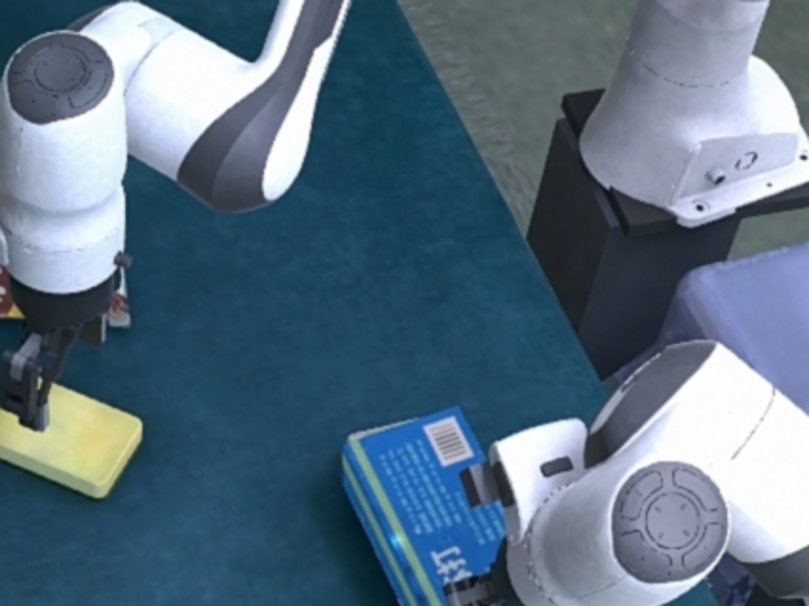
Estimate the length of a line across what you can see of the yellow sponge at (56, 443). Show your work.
Real size: about 7.7 cm
Edge pixels: (42, 480), (78, 393)
Size in pixels = sqrt((78 - 42)^2 + (480 - 393)^2) = 94 px
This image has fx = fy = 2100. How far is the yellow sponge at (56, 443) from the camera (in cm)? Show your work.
Distance = focal length * real size / size in pixels = 2100 * 7.7 / 94 = 172.0 cm
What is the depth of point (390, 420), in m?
1.743
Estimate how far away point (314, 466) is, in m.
1.703
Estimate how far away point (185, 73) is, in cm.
141.4
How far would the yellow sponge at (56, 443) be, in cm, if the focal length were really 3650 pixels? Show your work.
Distance = focal length * real size / size in pixels = 3650 * 7.7 / 94 = 299.0 cm
